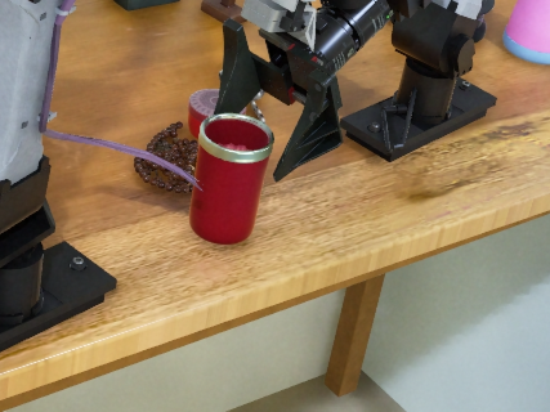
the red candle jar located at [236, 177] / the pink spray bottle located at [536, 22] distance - 64 cm
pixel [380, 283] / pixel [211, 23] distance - 86 cm
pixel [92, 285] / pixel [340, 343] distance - 137 cm
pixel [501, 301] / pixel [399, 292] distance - 25 cm
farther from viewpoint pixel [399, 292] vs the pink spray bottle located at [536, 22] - pixel [399, 292]
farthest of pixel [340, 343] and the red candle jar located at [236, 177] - pixel [340, 343]
